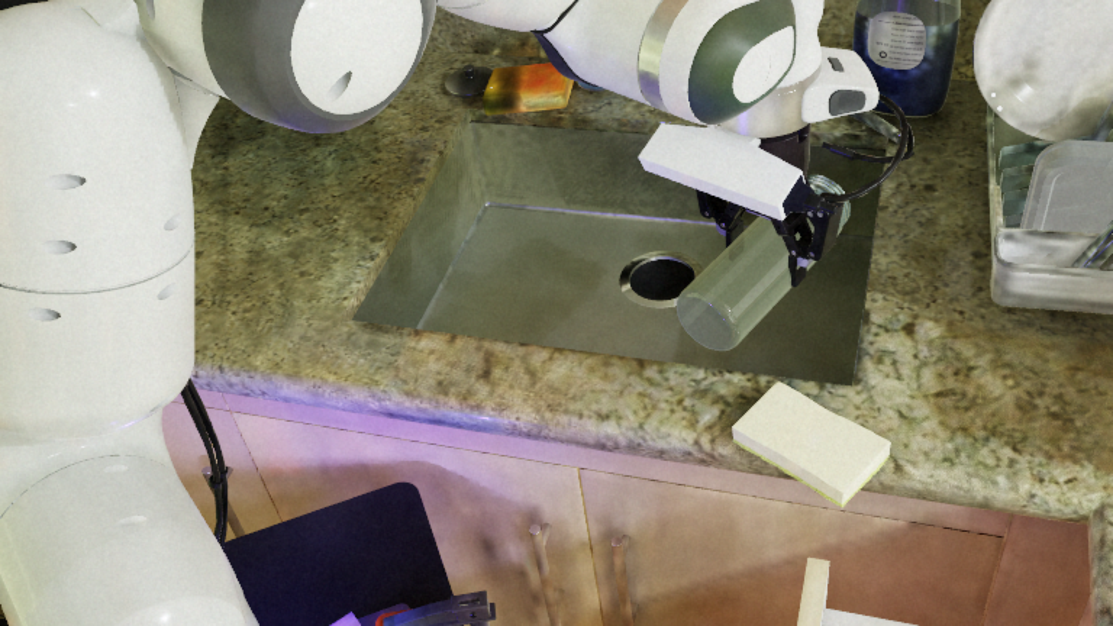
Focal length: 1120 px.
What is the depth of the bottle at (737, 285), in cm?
100.1
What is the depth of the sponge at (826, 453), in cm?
95.1
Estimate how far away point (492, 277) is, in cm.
142.5
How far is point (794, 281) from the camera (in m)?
1.02
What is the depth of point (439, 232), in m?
1.40
